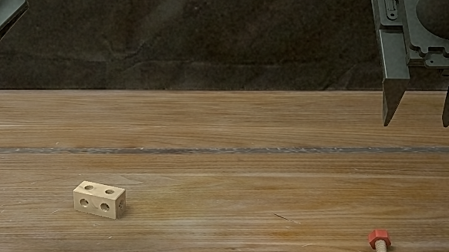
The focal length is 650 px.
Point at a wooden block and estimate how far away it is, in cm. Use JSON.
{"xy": [89, 192], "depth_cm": 82.8}
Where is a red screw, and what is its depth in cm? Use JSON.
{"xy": [383, 238], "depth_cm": 75.2}
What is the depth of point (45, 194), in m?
0.886
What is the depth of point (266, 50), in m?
1.205
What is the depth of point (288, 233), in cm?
79.8
